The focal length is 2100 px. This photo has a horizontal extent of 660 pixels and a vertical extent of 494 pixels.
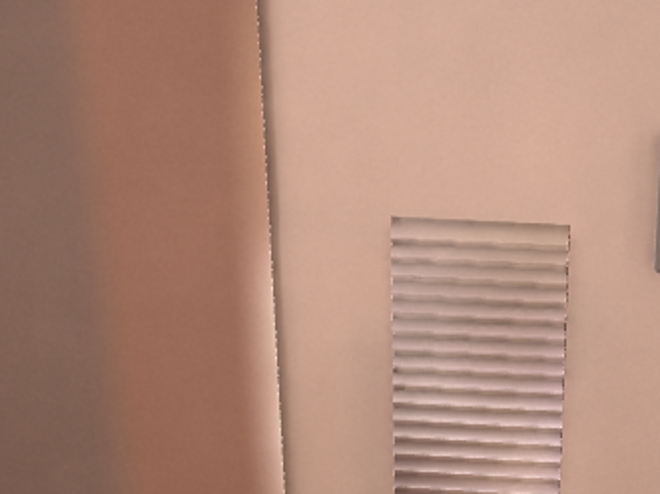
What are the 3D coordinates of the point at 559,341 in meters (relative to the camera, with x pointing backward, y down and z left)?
(-1.741, 0.079, -0.191)

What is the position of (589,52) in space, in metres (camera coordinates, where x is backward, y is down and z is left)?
(-1.604, -0.149, -0.198)

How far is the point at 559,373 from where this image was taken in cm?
174.8

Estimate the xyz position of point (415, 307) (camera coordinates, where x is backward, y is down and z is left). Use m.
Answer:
(-1.737, 0.050, -0.071)

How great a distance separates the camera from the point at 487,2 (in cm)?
159.6

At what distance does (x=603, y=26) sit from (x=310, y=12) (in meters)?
0.22

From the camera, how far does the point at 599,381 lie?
175.0 centimetres

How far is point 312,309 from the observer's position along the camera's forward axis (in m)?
1.75

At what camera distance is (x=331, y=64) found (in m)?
1.64

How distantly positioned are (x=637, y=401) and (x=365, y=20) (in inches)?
15.92

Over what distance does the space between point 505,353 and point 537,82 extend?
24.8 cm

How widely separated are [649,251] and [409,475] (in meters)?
0.31

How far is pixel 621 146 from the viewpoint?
164.0cm

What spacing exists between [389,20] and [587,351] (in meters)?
0.33

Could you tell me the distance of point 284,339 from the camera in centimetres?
177.3

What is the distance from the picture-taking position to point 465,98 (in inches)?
64.50

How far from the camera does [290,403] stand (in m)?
1.80
